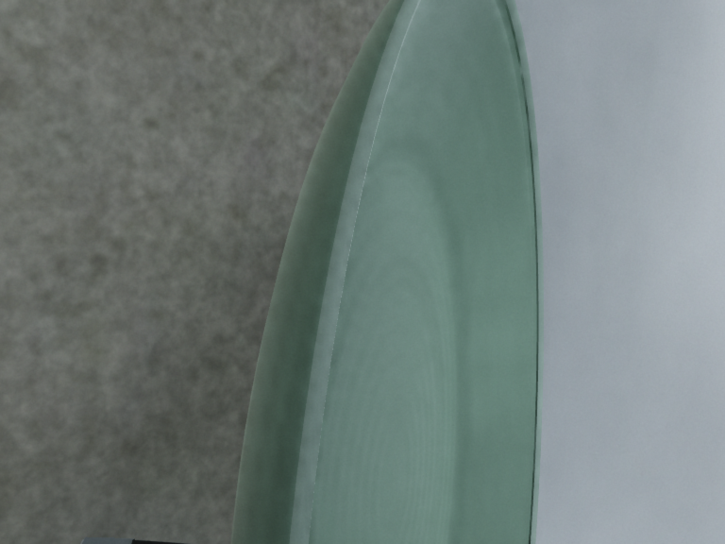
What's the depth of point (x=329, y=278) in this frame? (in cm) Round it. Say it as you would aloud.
Seven centimetres.

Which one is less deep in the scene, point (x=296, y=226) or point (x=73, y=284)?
Point (x=296, y=226).

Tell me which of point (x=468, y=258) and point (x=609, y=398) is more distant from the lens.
Point (x=609, y=398).

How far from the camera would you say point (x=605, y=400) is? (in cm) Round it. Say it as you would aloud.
Thirty-nine centimetres.

